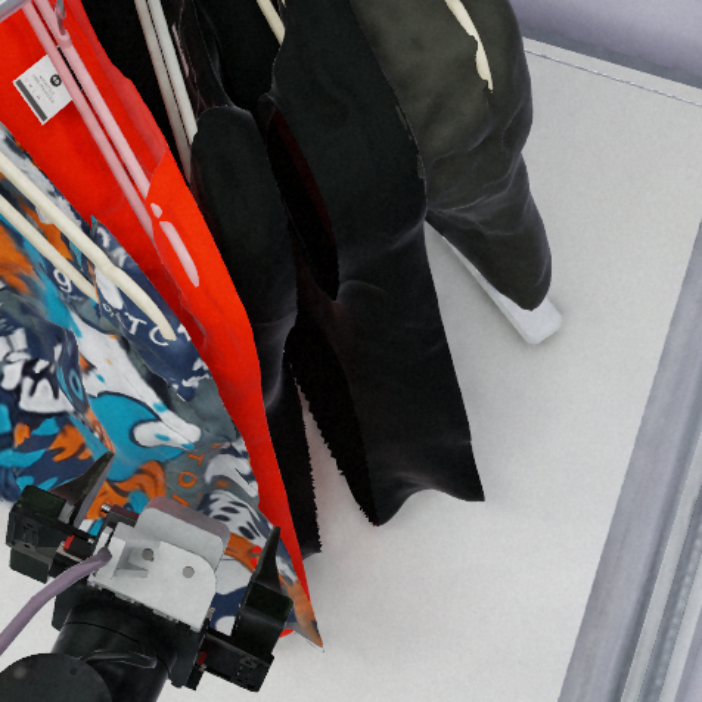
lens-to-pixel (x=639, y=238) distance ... 1.75 metres
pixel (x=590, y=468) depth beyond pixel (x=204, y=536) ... 0.62 metres
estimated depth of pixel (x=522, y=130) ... 1.34 metres
